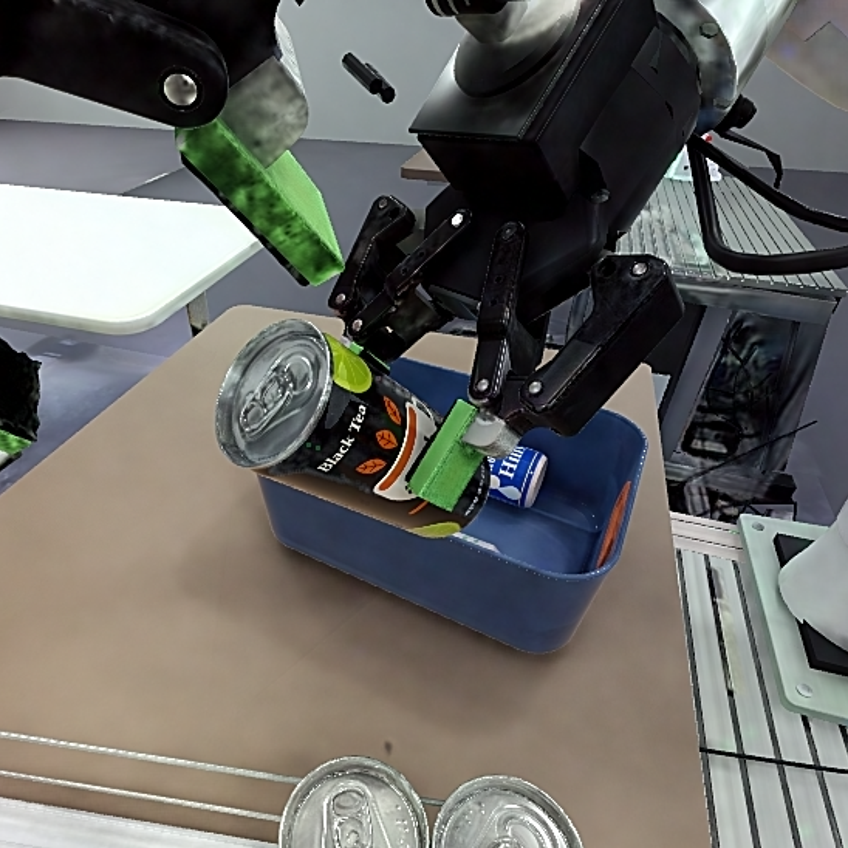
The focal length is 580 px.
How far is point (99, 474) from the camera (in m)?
0.578
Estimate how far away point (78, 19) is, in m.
0.065
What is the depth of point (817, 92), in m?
0.248
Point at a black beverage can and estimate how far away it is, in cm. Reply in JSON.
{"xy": [308, 440], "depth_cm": 17.7}
